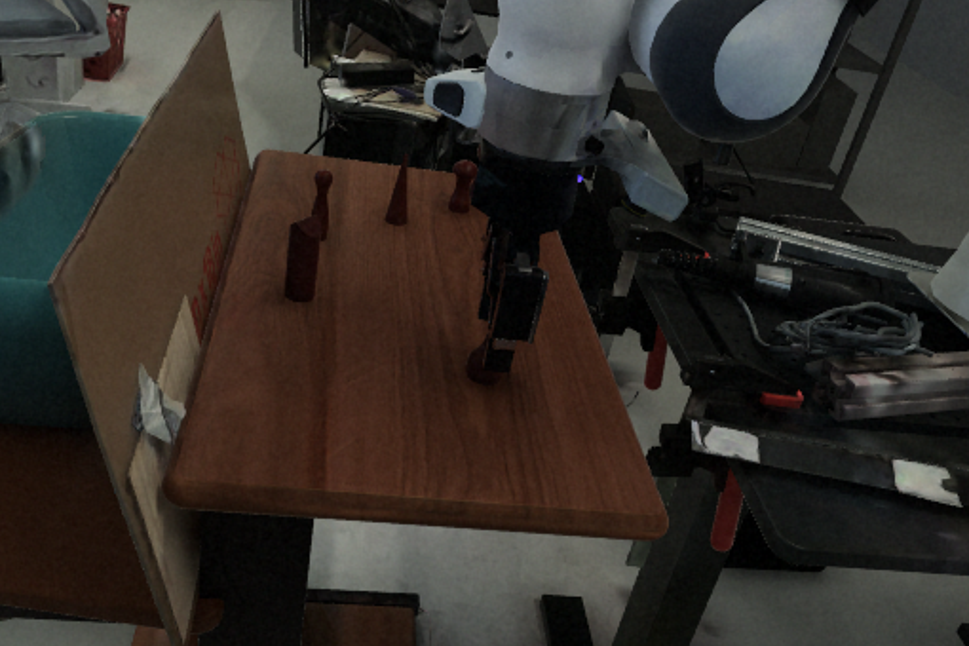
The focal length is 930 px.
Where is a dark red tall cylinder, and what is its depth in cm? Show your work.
Location: (301, 240)
Opposite edges: (299, 301), (306, 216)
Size in the image = √((306 - 299)² + (301 - 216)²) = 85 px
Physical size ≈ 7.6 cm
Depth = focal length × physical size / size in the image = 930 × 7.6 / 85 = 83.2 cm
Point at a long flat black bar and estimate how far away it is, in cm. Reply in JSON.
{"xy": [903, 472], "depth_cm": 73.9}
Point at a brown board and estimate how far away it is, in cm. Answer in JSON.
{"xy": [137, 291], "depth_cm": 62.8}
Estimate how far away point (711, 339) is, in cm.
91.6
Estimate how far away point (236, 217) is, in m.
0.98
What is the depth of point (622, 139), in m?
0.67
